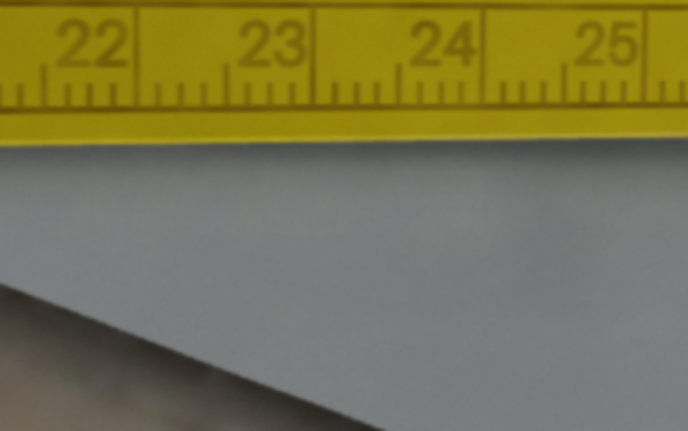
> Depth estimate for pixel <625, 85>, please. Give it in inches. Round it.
Roughly 11 inches.
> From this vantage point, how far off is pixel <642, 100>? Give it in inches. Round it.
Roughly 11 inches.
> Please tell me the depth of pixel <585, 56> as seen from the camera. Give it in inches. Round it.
Roughly 10 inches.
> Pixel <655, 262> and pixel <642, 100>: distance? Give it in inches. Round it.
Roughly 1 inch.
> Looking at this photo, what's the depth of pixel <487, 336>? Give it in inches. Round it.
Roughly 11 inches.
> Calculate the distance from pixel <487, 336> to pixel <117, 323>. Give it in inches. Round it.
Roughly 2 inches.
